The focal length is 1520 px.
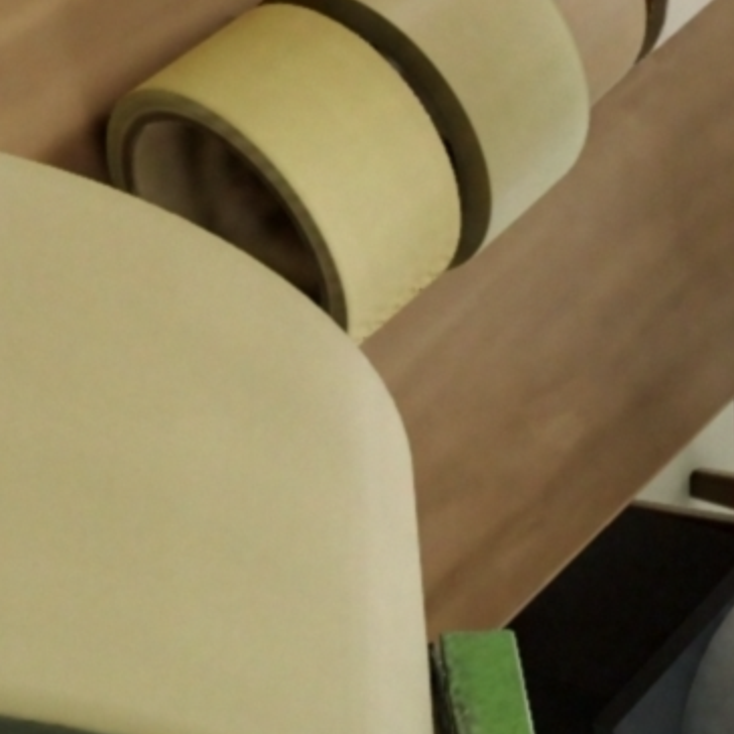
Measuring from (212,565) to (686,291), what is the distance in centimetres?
59.2

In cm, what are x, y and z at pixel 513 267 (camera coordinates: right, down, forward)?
(5.7, -3.9, 60.2)

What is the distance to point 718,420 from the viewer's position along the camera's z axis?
200.5cm

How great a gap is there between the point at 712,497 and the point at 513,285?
139.1 cm

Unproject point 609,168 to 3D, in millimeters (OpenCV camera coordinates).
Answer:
(100, -81, 633)

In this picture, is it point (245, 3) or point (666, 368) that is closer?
point (245, 3)

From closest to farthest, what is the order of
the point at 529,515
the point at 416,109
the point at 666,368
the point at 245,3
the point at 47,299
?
the point at 47,299
the point at 416,109
the point at 245,3
the point at 529,515
the point at 666,368

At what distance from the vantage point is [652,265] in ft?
2.17

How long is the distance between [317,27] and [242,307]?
0.32m

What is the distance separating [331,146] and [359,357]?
0.28 metres

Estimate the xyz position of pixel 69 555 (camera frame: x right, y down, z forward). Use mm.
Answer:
(-20, 13, 103)

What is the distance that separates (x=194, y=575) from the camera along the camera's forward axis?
0.356 ft

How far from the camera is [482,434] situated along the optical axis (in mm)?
604

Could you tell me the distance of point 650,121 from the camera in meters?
0.65

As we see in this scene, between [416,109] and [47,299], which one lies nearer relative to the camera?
[47,299]

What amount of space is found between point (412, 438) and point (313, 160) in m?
0.19

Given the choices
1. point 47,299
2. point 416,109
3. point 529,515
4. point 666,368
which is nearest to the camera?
point 47,299

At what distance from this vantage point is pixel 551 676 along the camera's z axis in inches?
31.19

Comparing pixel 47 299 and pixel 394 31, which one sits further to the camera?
pixel 394 31

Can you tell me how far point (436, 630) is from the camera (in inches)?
23.73

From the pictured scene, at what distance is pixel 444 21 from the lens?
0.43 meters

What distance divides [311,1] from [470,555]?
0.25m

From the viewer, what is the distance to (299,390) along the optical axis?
0.423ft
